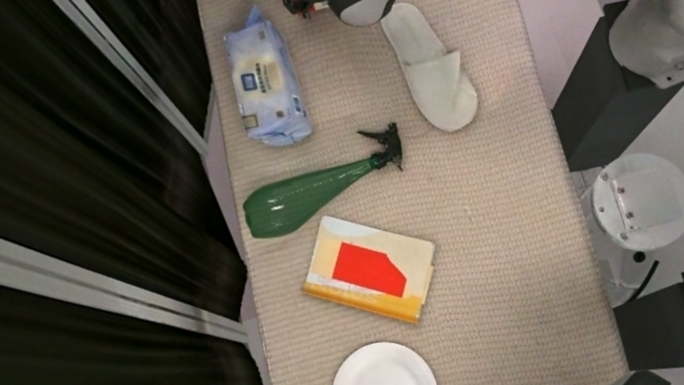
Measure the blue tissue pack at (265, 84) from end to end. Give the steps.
Actual span: about 23.4 cm
Opposite edges: (247, 20), (283, 144)
Span in pixels = sqrt((283 - 247)^2 + (144 - 20)^2) = 129 px
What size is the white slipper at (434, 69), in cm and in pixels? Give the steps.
Actual span: about 26.8 cm
Opposite edges: (405, 2), (460, 128)
Span in pixels = sqrt((460 - 405)^2 + (128 - 2)^2) = 137 px
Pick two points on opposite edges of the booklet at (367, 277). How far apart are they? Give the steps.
Actual span: about 14.5 cm
Opposite edges: (359, 308), (380, 228)
Span in pixels = sqrt((380 - 359)^2 + (308 - 228)^2) = 83 px
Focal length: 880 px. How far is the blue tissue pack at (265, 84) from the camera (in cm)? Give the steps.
Distance = focal length * actual span / span in pixels = 880 * 23.4 / 129 = 159.6 cm
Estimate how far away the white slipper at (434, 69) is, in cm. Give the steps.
Distance = focal length * actual span / span in pixels = 880 * 26.8 / 137 = 172.1 cm
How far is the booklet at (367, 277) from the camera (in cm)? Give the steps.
Distance = focal length * actual span / span in pixels = 880 * 14.5 / 83 = 153.7 cm
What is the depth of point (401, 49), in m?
1.663
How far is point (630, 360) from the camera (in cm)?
192.4
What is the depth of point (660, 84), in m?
1.577
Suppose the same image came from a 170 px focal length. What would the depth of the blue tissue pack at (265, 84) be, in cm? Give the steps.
Distance = focal length * actual span / span in pixels = 170 * 23.4 / 129 = 30.8 cm
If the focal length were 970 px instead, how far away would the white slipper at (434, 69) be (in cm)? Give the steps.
Distance = focal length * actual span / span in pixels = 970 * 26.8 / 137 = 189.8 cm
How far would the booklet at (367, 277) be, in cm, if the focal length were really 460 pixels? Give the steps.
Distance = focal length * actual span / span in pixels = 460 * 14.5 / 83 = 80.4 cm
